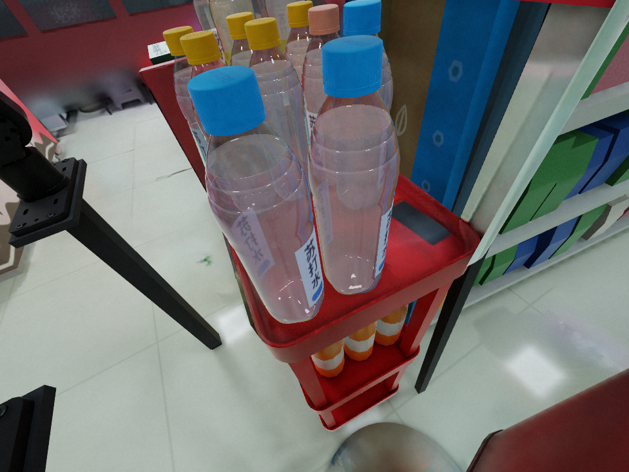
Hey, which is nearer the camera, the blue cap bottle near (353, 249) or the point at (28, 198)?
Answer:
blue cap bottle near (353, 249)
Find the distance between the point at (476, 454) and the camera. (in m) Just the number.
Answer:
0.163
So which is further, the point at (6, 126) or the point at (569, 153)?
Answer:
point at (569, 153)
